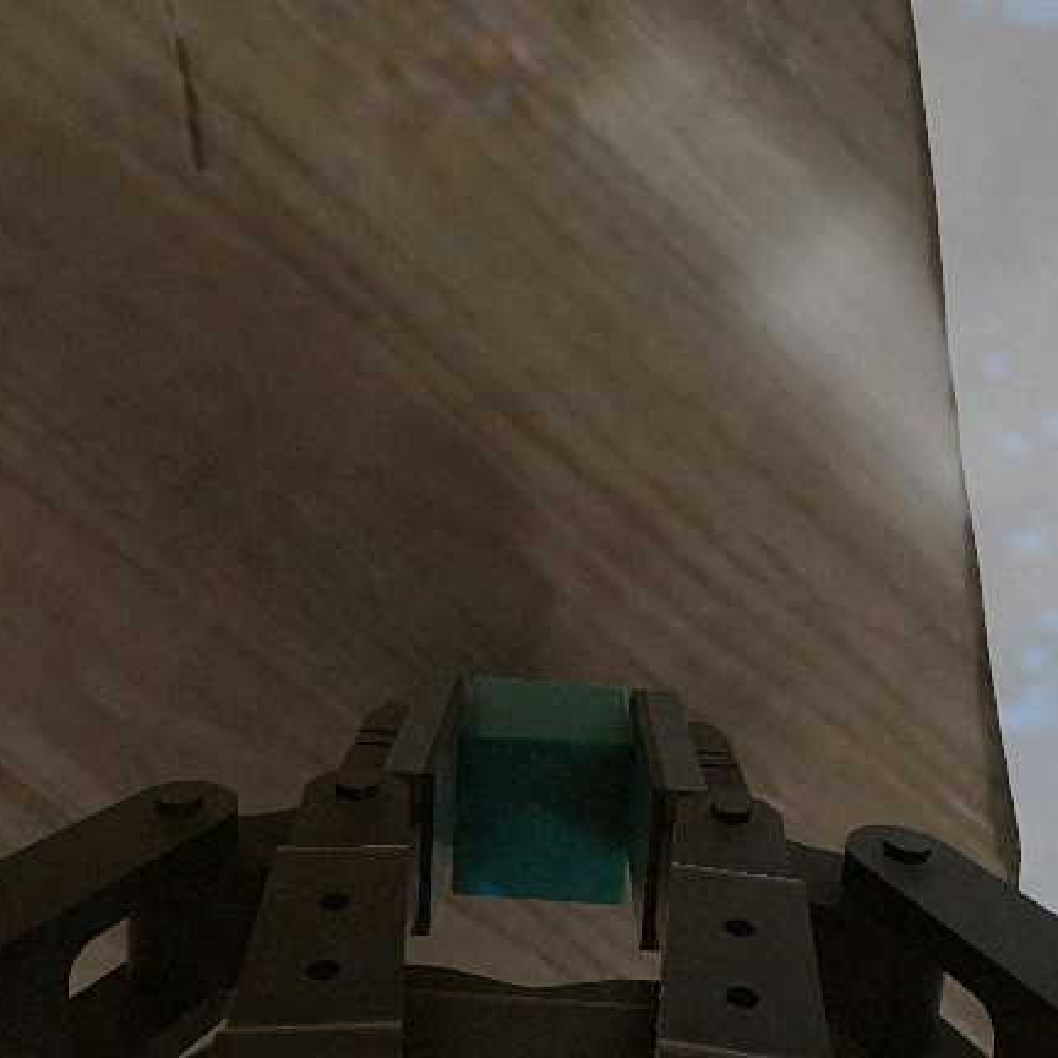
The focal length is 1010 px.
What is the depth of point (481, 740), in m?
0.146
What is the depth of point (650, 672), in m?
0.194
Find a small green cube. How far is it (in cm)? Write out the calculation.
Location: (530, 811)
Opposite edges: (536, 901), (550, 681)
Apparent size = sqrt((550 - 536)**2 + (901 - 681)**2) = 220 px
Real size ~ 3.5 cm
Distance from the camera = focal length * real size / apparent size = 1010 * 3.5 / 220 = 16.1 cm
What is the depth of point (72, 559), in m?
0.191
